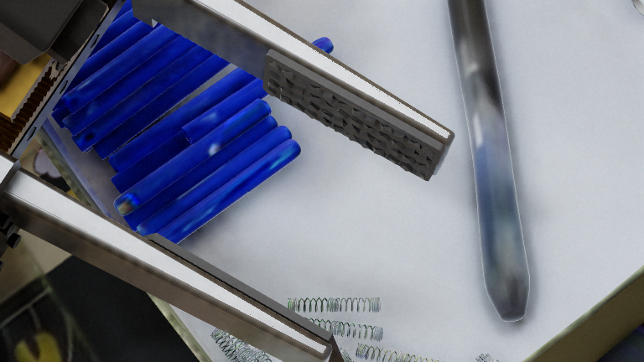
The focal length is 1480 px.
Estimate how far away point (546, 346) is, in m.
0.384
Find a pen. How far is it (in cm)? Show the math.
Pixel: (513, 271)
Edge pixels: (473, 161), (511, 156)
Size in pixels = √((511 - 473)² + (161 - 156)²) = 38 px
Actual size ≈ 1.1 cm
Distance = focal length · actual size / size in pixels = 1480 · 1.1 / 38 = 42.8 cm
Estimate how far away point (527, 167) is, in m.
0.447
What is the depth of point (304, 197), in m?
0.462
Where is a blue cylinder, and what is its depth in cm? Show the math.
Pixel: (146, 192)
Edge pixels: (116, 210), (265, 105)
Size in pixels = √((265 - 116)² + (210 - 105)²) = 182 px
Actual size ≈ 5.7 cm
Distance = focal length · actual size / size in pixels = 1480 · 5.7 / 182 = 46.4 cm
